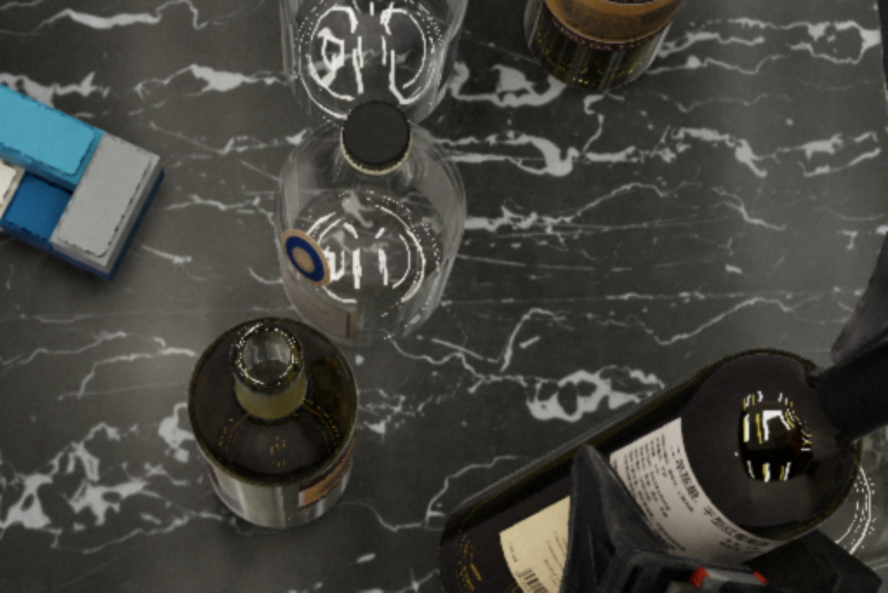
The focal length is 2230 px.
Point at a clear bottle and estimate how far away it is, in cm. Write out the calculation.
Pixel: (393, 266)
Opposite edges: (275, 230), (463, 230)
Apparent size = 463 − 275 = 188 px
Actual size ≈ 8.8 cm
Depth = focal length × actual size ÷ apparent size = 2230 × 8.8 ÷ 188 = 104.4 cm
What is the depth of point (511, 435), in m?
1.152
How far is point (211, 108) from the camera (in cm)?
119.2
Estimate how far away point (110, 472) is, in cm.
114.7
